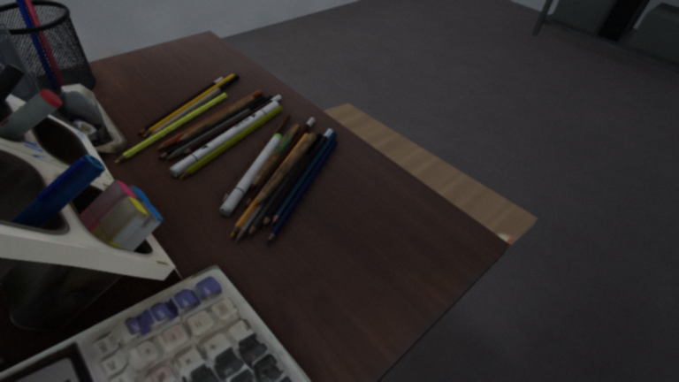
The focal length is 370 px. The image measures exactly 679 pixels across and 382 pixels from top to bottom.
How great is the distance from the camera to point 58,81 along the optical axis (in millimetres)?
465

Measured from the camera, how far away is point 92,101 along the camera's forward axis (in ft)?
1.346

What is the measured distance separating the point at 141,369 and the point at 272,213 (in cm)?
16.4

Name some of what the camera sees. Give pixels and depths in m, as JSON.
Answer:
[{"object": "black mesh cup", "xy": [89, 81], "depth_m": 0.491}, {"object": "navy coloured pencil", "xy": [316, 169], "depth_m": 0.404}, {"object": "brown wood-textured pencil", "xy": [189, 135], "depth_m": 0.430}, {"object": "light grey coloured pencil", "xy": [201, 102], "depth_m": 0.481}]

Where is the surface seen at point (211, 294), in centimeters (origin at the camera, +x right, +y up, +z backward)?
(-10.0, -8.1, -28.7)

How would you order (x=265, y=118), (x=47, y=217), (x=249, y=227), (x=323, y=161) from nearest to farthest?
(x=47, y=217) → (x=249, y=227) → (x=323, y=161) → (x=265, y=118)

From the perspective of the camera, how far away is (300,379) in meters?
0.252

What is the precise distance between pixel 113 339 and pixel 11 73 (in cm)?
22.4

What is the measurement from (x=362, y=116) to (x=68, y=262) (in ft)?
2.653

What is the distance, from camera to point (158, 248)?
0.291 meters

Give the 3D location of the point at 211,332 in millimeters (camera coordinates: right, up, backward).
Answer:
(-93, -104, -268)

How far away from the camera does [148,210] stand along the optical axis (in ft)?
0.916

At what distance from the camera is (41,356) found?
239 millimetres

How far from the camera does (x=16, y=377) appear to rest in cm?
22.7

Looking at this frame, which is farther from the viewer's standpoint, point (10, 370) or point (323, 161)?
point (323, 161)

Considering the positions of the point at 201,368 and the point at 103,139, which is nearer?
the point at 201,368

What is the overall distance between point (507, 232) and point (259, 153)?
515 millimetres

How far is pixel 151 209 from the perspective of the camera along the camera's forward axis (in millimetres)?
285
